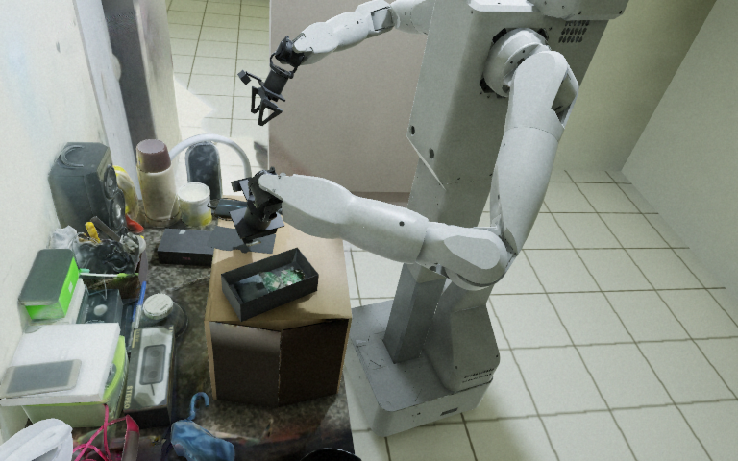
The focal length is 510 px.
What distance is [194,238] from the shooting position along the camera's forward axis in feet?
5.13

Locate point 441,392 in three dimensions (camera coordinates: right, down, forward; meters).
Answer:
(0.277, 0.618, 1.946)

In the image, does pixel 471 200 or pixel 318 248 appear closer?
pixel 318 248

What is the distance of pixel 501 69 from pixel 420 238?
46.2 cm

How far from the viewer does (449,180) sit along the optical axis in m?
1.39

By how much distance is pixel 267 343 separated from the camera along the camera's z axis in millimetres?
1075

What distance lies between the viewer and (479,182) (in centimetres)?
143.8

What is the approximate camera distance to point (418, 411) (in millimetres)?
1935

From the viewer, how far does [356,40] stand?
163.0cm

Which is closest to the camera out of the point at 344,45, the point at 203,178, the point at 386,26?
the point at 344,45

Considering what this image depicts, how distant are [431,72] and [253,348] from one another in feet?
2.58

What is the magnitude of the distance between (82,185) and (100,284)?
265mm

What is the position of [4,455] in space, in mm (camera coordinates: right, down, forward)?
(-634, 392, 886)

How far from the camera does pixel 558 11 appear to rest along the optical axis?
1123 mm

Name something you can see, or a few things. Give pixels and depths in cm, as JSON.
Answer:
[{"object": "chair", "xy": [209, 154], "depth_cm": 180.2}, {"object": "black box", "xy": [272, 263], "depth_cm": 114.4}, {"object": "printed product box", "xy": [141, 388], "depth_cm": 113.9}, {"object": "white box", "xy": [68, 346], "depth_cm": 113.6}, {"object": "phone", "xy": [56, 376], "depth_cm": 107.1}]

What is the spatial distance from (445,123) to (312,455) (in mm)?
836

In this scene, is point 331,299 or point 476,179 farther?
point 476,179

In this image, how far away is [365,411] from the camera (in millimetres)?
2027
